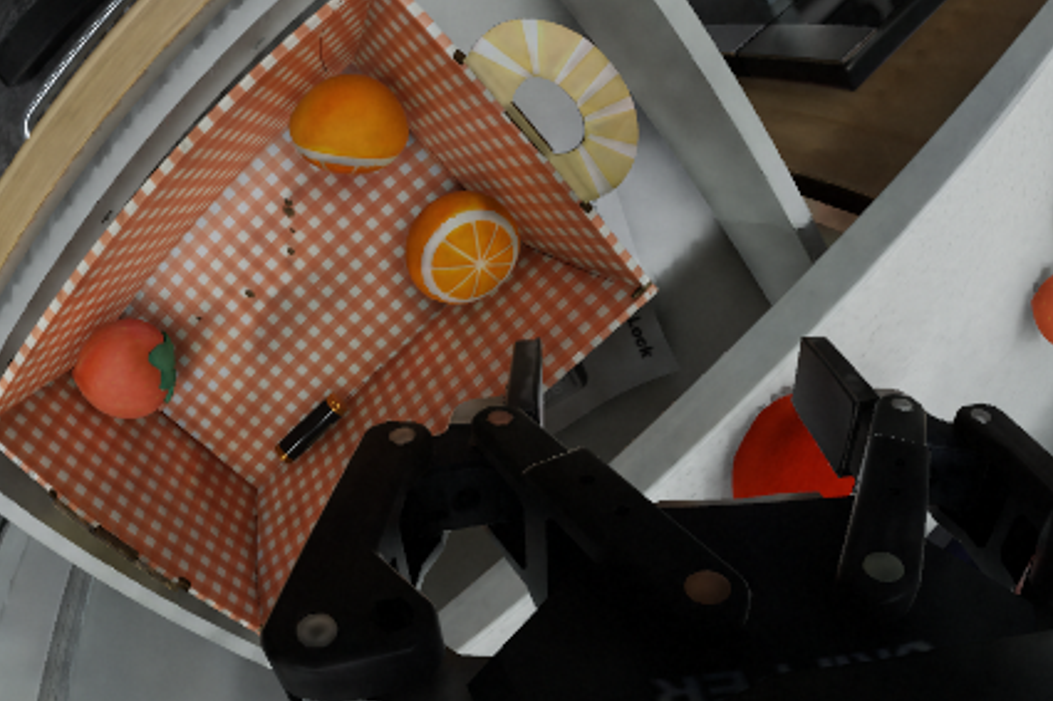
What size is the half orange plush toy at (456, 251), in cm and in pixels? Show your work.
Actual size ≈ 5.7 cm
Edge pixels: (419, 289), (502, 205)
Size in pixels = √((502 − 419)² + (289 − 205)²) = 118 px
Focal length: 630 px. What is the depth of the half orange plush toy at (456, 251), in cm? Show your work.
Depth = focal length × actual size / size in pixels = 630 × 5.7 / 118 = 30.4 cm
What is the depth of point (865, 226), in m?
0.264
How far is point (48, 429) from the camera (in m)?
0.229
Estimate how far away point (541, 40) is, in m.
0.215
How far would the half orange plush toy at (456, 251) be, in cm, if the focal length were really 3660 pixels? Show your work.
Depth = focal length × actual size / size in pixels = 3660 × 5.7 / 118 = 176.8 cm
